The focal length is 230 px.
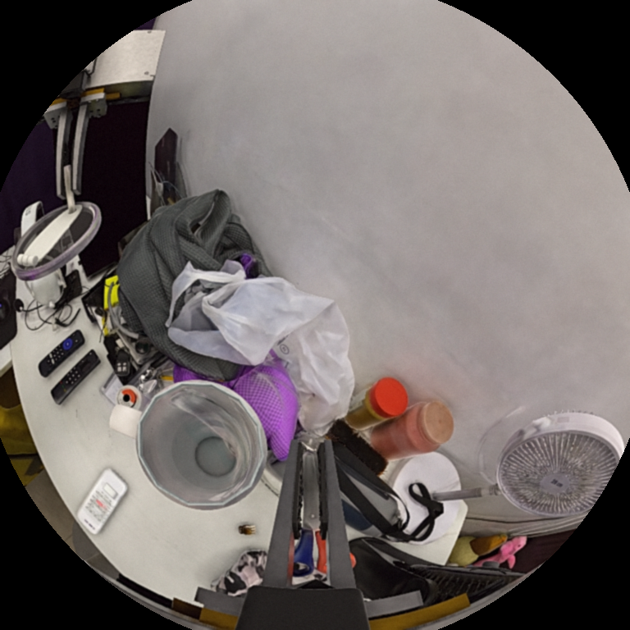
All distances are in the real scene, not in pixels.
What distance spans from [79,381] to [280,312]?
425 millimetres

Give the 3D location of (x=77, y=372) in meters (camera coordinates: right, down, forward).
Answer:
(-0.452, 0.110, 0.267)

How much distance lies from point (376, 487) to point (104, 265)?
77.0cm

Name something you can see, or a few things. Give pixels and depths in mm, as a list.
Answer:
- white plastic bag (297, 325): 284 mm
- white container (216, 463): 305 mm

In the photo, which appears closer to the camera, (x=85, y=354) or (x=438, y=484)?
(x=85, y=354)

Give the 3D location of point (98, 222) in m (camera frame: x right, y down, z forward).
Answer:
(-0.182, -0.077, 0.123)

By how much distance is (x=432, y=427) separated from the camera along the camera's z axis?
0.31 meters

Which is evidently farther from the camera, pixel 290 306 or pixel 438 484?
pixel 438 484

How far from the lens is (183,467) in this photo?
0.693 feet

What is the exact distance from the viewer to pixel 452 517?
0.32 metres

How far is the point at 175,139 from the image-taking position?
0.38 m

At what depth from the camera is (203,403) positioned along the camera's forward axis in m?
0.20

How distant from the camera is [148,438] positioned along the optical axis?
0.13m

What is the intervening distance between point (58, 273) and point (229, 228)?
40.9 cm

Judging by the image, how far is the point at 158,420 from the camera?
15.3 centimetres

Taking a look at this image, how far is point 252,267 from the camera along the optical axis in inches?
16.23

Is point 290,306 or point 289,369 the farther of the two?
point 289,369

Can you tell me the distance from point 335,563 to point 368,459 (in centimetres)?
37.4
